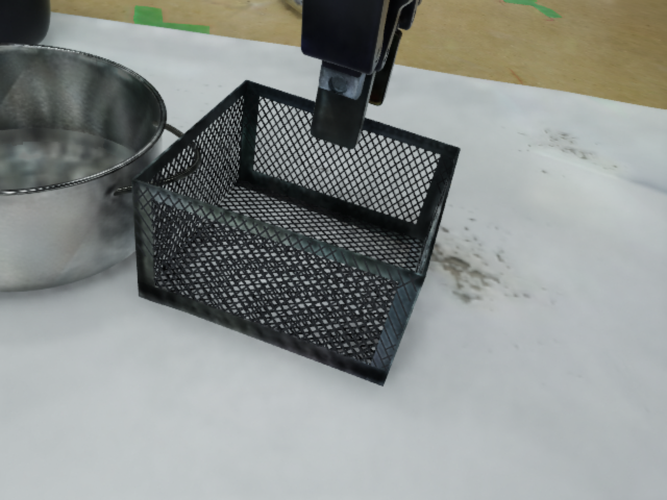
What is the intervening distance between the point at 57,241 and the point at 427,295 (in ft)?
0.53

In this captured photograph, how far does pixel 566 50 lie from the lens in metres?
0.60

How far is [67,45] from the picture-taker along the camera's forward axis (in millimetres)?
394

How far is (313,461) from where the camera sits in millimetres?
200

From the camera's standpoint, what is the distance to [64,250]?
0.22 meters

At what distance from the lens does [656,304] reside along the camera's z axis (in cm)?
30.0

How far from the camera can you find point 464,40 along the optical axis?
0.57 meters

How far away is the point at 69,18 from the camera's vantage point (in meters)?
0.41

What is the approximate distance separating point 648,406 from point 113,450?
21.7 centimetres

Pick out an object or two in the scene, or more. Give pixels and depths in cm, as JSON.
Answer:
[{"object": "black mesh basket", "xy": [295, 193], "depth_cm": 31.0}]

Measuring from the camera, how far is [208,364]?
0.22 metres

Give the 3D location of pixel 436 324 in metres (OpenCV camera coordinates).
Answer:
(0.047, 0.034, 0.261)

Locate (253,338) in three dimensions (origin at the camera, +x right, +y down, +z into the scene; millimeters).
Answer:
(-33, 36, 236)

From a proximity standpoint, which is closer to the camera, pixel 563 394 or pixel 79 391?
pixel 79 391

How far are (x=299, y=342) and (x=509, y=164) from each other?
0.23 meters

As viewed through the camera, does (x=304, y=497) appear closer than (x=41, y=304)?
Yes

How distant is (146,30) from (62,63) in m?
0.15

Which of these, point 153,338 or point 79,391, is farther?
point 153,338
